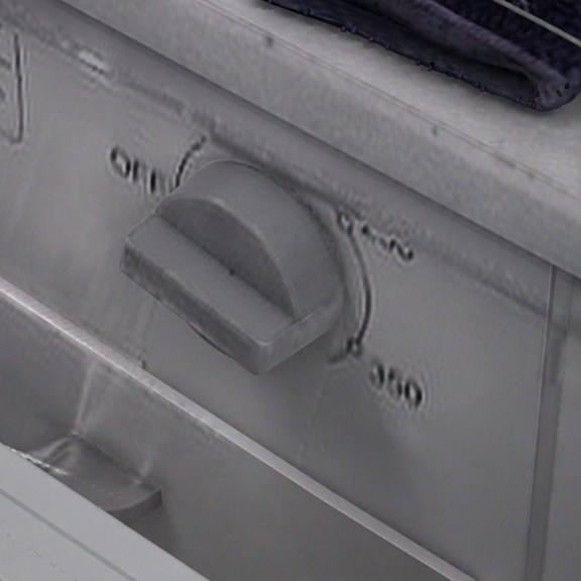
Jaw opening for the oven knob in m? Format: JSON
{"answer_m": 0.041}
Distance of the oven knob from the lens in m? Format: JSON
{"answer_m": 0.537}
